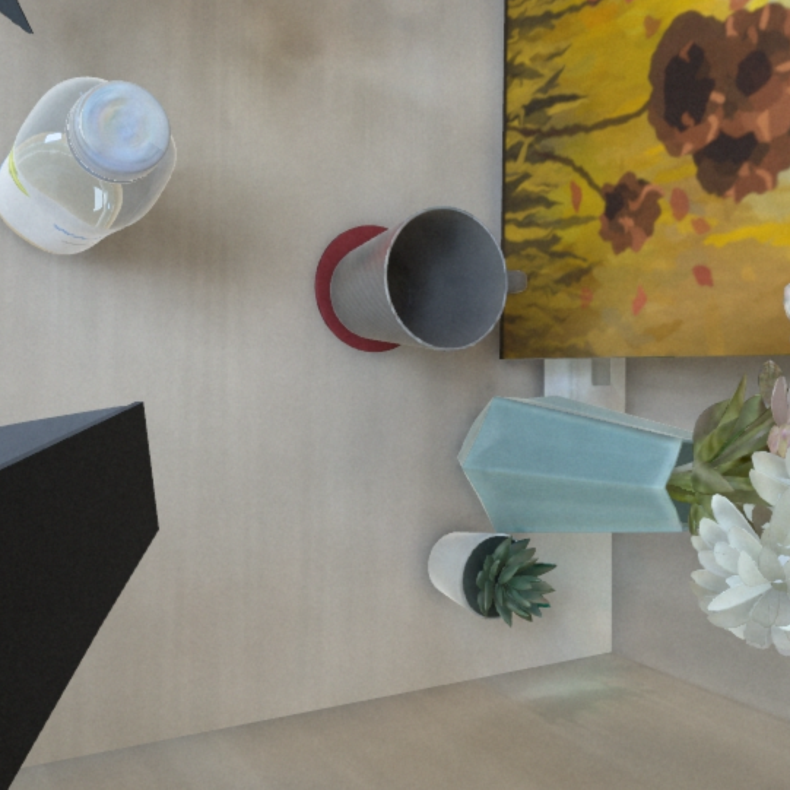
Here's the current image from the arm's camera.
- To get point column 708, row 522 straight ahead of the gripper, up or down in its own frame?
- down
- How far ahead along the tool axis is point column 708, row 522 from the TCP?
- 0.281 meters
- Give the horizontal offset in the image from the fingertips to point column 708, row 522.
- 0.111 meters to the right
